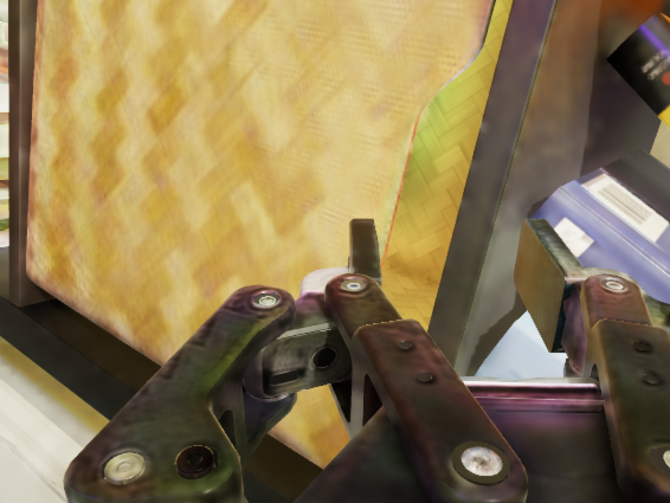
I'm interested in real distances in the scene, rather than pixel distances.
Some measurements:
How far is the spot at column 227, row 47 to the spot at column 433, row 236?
359 mm.

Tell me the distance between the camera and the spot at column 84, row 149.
386 mm.

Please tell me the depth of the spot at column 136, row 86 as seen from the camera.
348 mm.

